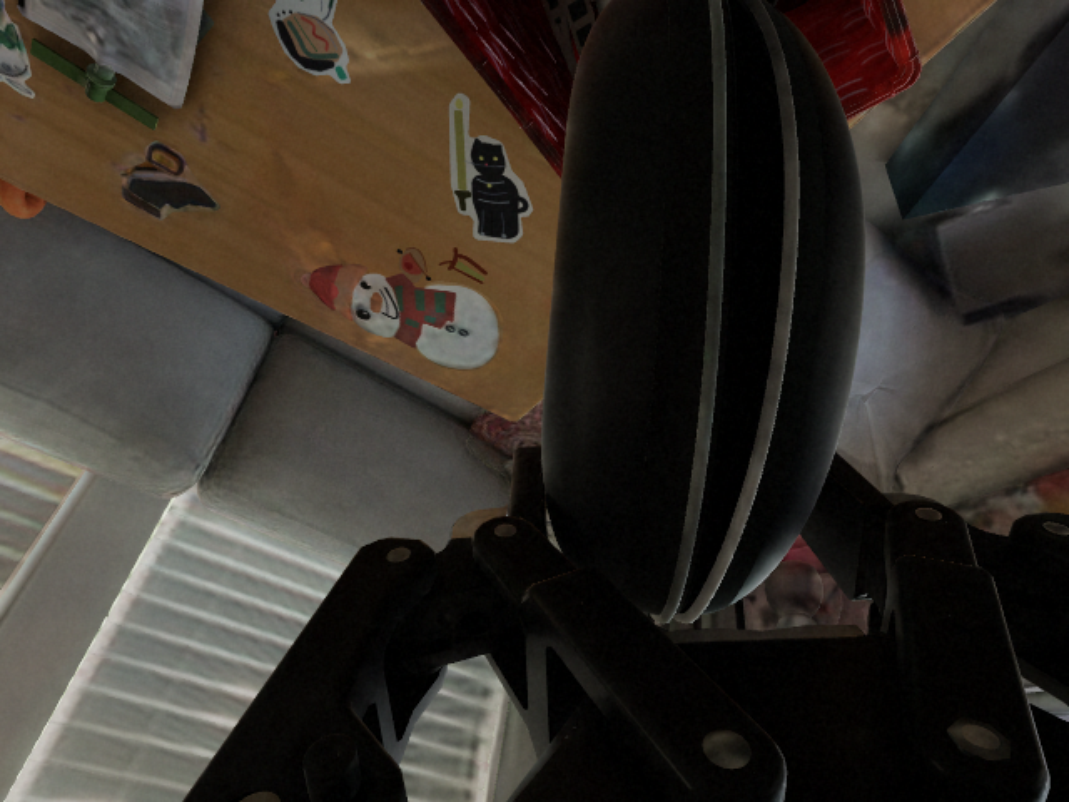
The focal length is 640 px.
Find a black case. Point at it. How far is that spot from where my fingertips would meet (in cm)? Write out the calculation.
Where the fingertips would meet: at (659, 468), depth ~ 16.6 cm
Black case: at (717, 386), depth ~ 11.2 cm
Forward = object depth - fingertip depth = 11.2 - 16.6 = -5.4 cm
Right of the fingertips ~ -0.1 cm
Down from the fingertips ~ -2.0 cm
Total distance = sqrt(forward**2 + right**2 + down**2) = sqrt((-5.4)**2 + (-0.1)**2 + (-2.0)**2) = 5.8 cm
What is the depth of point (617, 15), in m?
0.14
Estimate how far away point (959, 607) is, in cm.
8.4
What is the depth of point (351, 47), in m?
0.33
